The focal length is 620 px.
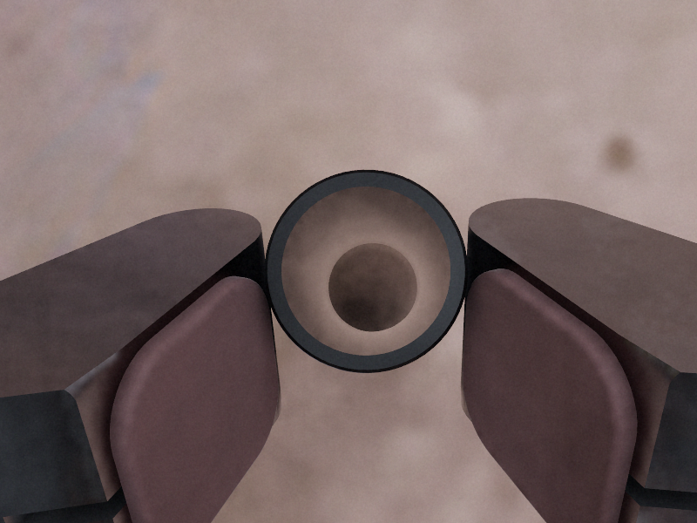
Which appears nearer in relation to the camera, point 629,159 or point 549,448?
point 549,448

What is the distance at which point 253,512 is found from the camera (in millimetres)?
193

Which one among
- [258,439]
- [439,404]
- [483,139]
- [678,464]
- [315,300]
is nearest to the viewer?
[678,464]

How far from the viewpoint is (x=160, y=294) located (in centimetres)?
7.6

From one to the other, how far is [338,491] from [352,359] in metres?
0.122

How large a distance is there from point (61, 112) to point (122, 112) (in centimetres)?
2.2

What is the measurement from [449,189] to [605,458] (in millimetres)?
157

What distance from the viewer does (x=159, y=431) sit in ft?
0.227

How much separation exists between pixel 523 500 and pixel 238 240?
0.144 metres

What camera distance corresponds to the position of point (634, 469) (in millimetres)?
65

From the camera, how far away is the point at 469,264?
0.301ft

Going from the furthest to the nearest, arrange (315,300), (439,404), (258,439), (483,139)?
(483,139)
(439,404)
(315,300)
(258,439)

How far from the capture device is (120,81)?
0.744 feet

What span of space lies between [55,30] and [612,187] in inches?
8.21

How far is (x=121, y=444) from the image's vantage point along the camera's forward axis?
2.56 inches

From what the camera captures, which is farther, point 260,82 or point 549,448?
point 260,82

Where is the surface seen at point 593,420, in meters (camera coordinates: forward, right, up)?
(0.066, 0.027, -0.017)

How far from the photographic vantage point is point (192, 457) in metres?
0.076

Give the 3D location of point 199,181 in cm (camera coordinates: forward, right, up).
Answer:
(21.9, -5.2, 2.8)

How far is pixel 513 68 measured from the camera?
0.225 meters

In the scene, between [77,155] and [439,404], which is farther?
[77,155]

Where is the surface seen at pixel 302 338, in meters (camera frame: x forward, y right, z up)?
(0.086, -0.006, -0.011)
